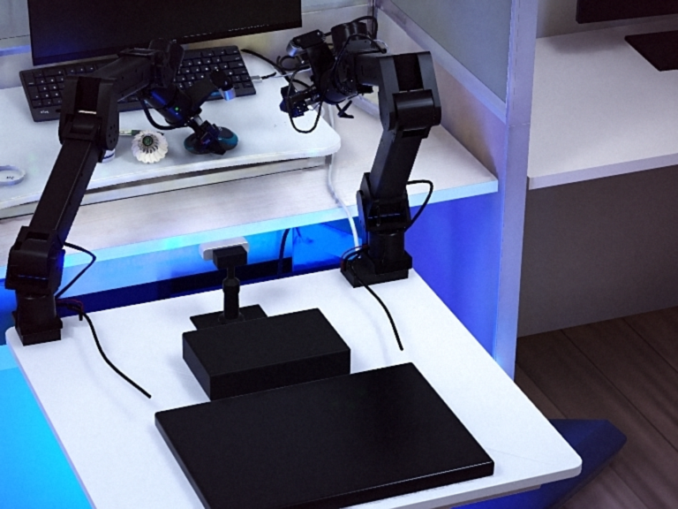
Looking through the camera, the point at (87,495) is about 3.1 meters away.
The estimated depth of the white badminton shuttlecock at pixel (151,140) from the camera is 4.0 meters.
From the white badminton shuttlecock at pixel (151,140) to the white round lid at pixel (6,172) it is 0.3 meters.
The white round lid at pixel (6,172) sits 3.9 meters from the camera.
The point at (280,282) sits 3.7 meters from the camera.
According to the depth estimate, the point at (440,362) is 3.5 meters from the camera.
